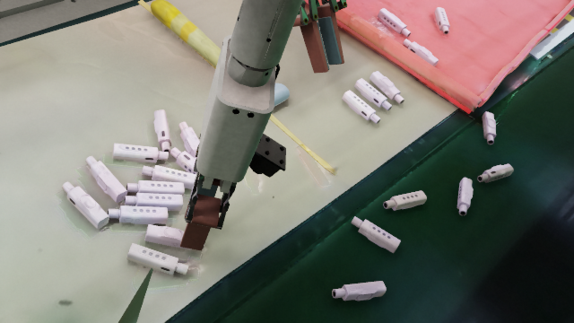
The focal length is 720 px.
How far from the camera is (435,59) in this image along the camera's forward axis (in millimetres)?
1018

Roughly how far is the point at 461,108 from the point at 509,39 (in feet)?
0.729

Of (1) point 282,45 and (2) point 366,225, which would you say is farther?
(2) point 366,225

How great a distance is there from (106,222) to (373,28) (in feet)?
1.661

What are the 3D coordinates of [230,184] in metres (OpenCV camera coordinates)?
(-0.046, 0.019, 0.587)

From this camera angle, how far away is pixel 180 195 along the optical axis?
725 mm

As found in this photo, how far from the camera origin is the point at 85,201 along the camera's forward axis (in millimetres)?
683

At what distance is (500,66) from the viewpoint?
1.085 meters

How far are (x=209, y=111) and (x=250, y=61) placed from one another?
0.201 ft

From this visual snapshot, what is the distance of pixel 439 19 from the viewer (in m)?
1.106

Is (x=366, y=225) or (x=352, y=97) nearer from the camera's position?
(x=366, y=225)

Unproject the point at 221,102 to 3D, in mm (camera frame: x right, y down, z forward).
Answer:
(-47, -42, 522)

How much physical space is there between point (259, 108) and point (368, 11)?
23.37 inches

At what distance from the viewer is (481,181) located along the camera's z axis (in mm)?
910

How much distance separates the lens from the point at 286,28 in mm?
508

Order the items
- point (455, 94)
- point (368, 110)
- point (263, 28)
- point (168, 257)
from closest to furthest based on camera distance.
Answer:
point (263, 28)
point (168, 257)
point (368, 110)
point (455, 94)

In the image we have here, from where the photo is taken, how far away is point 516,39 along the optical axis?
1.160 meters

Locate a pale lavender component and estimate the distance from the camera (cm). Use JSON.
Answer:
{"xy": [390, 17], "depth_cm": 105.7}
